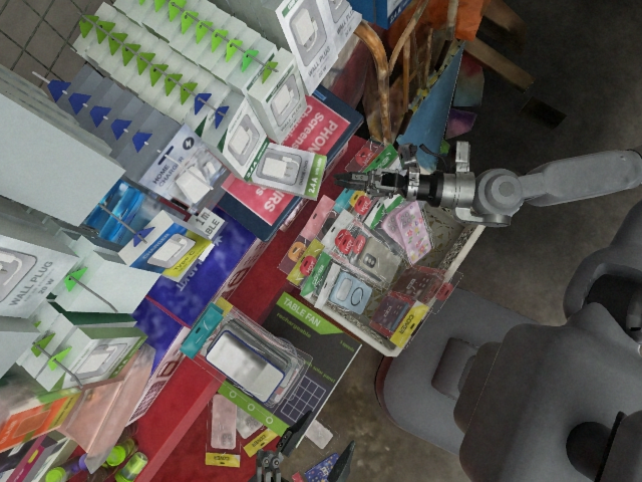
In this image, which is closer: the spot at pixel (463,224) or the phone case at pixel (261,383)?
phone case at pixel (261,383)

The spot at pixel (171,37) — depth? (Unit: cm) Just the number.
64.6

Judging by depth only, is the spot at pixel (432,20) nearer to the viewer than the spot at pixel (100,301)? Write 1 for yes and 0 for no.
0

